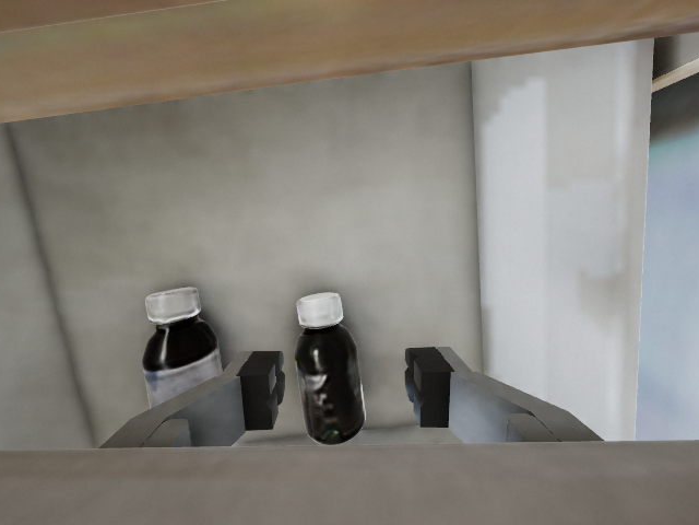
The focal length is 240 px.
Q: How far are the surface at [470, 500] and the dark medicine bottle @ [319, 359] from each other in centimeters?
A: 13.6 centimetres
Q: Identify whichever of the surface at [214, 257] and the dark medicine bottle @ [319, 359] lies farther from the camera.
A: The surface at [214, 257]
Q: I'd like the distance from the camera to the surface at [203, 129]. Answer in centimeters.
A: 16.9 centimetres
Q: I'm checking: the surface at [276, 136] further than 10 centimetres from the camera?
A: Yep
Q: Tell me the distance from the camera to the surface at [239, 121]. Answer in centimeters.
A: 17.0 centimetres
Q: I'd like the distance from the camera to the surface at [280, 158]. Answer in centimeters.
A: 17.4 centimetres
